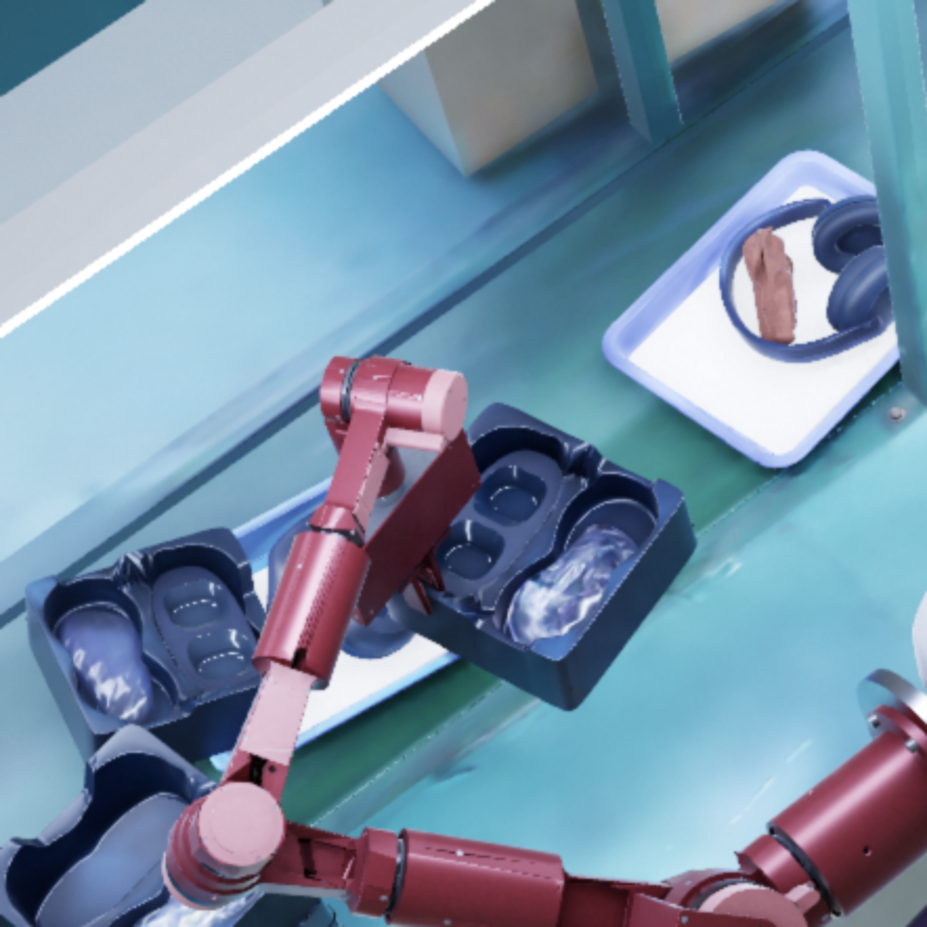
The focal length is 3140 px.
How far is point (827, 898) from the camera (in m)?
2.339
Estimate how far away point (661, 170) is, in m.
3.295
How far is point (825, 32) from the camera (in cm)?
337.1
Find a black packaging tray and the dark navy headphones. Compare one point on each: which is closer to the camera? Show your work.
Black packaging tray: pixel (628, 493), depth ≈ 271.6 cm
Dark navy headphones: pixel (850, 242), depth ≈ 315.8 cm
Comparison: 271.6 < 315.8
Closer: black packaging tray
